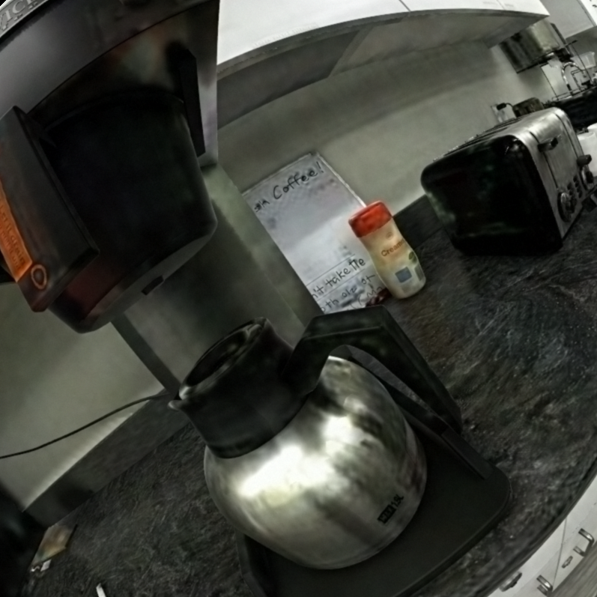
Tell me how far into the scene the silver coffee pot at (x=267, y=427) sits, measured from the camera. Give it in cm. 16.4 centimeters
Quick sanity check: the point at (x=120, y=315) more than 10 centimeters out from the camera? yes
The black coffee maker funnel at (x=108, y=240) is how far from the camera? Give it in cm. 12.0 centimeters
please estimate depth for the point at (x=509, y=75)
Give it in cm. 79.1 centimeters
The point at (x=431, y=434) and the point at (x=131, y=139): which one is nearer to the camera? the point at (x=131, y=139)
